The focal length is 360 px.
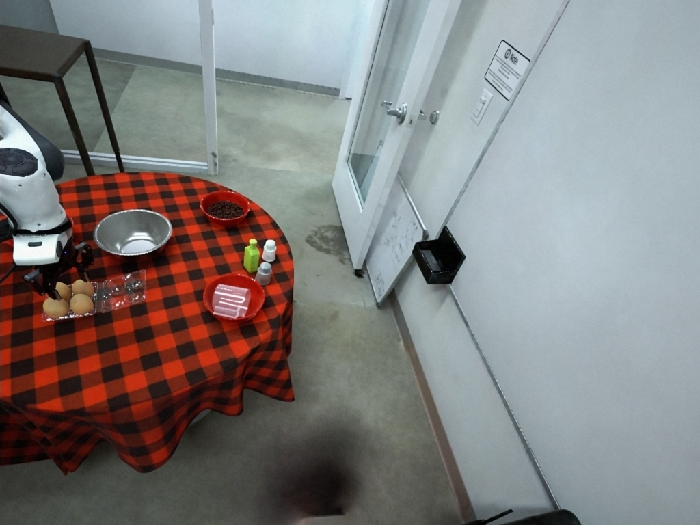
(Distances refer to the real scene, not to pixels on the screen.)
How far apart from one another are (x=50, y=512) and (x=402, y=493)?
4.094ft

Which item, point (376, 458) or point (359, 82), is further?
point (359, 82)

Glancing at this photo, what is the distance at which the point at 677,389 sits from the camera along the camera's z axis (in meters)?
0.753

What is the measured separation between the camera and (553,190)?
105.5 centimetres

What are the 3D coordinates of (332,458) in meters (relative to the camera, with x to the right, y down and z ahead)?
(-0.073, 0.821, 1.505)

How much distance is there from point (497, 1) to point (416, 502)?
1.956 metres

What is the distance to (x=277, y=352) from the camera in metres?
1.081

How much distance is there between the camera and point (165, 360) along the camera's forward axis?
0.884 metres

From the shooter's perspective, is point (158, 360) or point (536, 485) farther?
point (536, 485)

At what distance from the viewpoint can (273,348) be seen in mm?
1059

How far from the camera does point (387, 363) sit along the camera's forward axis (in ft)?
6.175

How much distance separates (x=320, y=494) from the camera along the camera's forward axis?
1.405 metres

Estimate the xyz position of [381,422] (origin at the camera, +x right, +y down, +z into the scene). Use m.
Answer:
(0.147, 0.740, 1.658)

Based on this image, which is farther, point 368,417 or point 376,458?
point 368,417

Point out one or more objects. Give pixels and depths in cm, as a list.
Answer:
- green bottle (249, 262): 110.3 cm
- clear egg carton (130, 283): 97.3 cm
- red bowl (232, 195): 130.6 cm
- translucent pink container (223, 301): 96.3 cm
- metal bowl (132, 227): 111.7 cm

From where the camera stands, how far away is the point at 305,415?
160.0 centimetres

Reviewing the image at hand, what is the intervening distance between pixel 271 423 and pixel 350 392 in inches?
15.45

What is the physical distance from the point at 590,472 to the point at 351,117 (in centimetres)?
219.7
